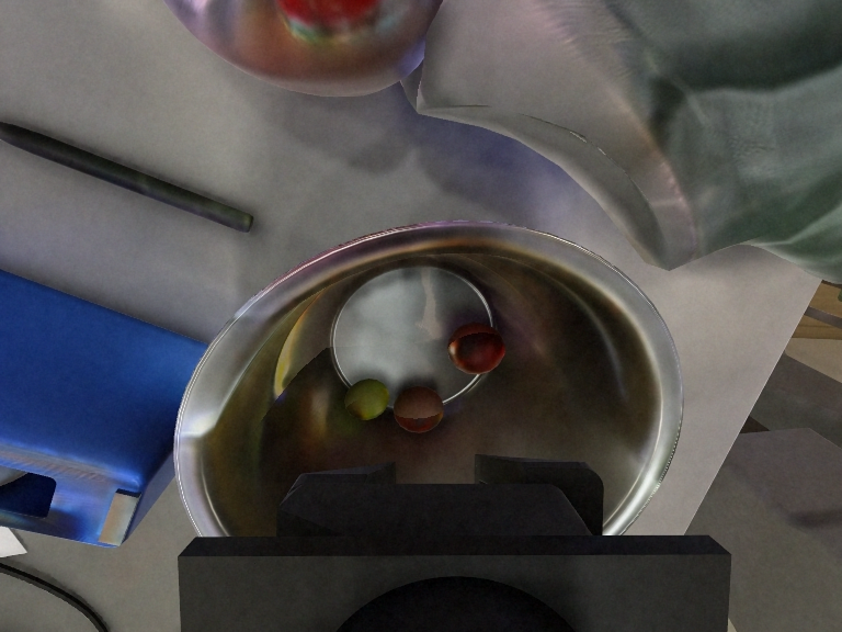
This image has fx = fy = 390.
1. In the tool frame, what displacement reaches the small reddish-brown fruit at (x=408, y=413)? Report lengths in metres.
0.014 m left, 0.012 m up, 0.050 m forward.
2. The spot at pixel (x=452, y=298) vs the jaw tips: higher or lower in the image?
Higher.
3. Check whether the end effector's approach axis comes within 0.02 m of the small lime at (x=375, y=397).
No.
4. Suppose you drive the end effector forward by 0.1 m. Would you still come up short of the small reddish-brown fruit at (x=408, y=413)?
No.
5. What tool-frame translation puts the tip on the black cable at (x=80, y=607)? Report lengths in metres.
0.251 m left, 0.146 m down, 0.099 m forward.
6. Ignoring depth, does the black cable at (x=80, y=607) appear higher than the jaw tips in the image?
No.
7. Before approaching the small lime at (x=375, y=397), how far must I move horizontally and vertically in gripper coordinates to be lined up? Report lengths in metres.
0.032 m left, 0.021 m up.
